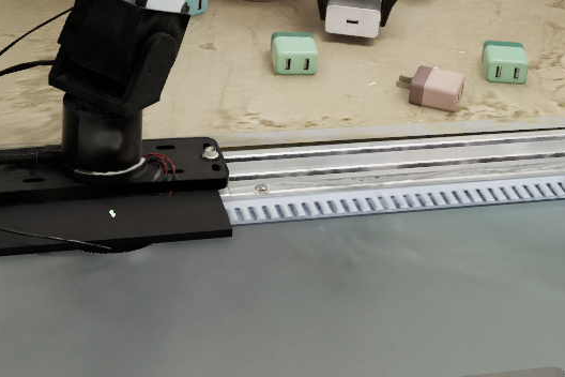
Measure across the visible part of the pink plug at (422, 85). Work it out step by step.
Real size: about 6.2 cm
Edges: (399, 81), (463, 94)
Size in pixels = sqrt((463 - 399)^2 + (94 - 81)^2) = 65 px
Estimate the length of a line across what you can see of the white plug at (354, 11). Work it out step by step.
Real size: about 5.4 cm
Edges: (326, 8), (379, 14)
Size in pixels = sqrt((379 - 326)^2 + (14 - 8)^2) = 53 px
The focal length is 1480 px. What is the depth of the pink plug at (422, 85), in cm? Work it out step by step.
Depth = focal length * real size / size in pixels = 1480 * 6.2 / 65 = 141.2 cm
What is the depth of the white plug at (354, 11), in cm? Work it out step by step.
Depth = focal length * real size / size in pixels = 1480 * 5.4 / 53 = 150.8 cm
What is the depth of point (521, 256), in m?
1.18
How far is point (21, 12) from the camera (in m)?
1.48
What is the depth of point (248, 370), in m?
1.01
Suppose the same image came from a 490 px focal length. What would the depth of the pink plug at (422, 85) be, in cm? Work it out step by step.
Depth = focal length * real size / size in pixels = 490 * 6.2 / 65 = 46.7 cm
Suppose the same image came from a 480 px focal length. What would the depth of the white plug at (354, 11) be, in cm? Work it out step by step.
Depth = focal length * real size / size in pixels = 480 * 5.4 / 53 = 48.9 cm
